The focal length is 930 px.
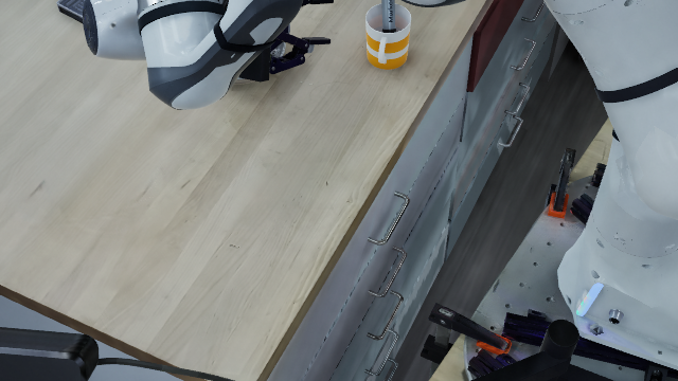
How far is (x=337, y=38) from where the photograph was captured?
1.566 metres

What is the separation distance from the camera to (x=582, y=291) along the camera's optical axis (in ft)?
3.735

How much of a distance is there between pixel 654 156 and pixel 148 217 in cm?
74.4

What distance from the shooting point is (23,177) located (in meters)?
1.388

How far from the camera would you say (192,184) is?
1375mm

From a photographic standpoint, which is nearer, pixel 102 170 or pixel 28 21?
pixel 102 170

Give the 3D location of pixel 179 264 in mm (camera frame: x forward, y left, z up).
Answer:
(1288, 220, -102)

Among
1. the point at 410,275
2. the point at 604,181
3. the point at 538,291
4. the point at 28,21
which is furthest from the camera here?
the point at 410,275

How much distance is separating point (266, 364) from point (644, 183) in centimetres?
54.5

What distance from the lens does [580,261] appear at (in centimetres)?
114.0

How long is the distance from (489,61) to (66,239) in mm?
917

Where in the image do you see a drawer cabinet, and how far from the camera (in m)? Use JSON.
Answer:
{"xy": [513, 89], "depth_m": 2.219}

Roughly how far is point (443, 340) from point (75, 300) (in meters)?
0.496

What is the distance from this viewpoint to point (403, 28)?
1517mm

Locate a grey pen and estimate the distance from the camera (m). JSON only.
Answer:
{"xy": [389, 7], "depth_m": 1.476}

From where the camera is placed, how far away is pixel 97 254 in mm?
1300

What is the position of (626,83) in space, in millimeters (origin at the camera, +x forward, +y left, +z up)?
(850, -262, 98)

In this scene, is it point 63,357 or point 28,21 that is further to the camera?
point 28,21

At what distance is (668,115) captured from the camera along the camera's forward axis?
0.845 meters
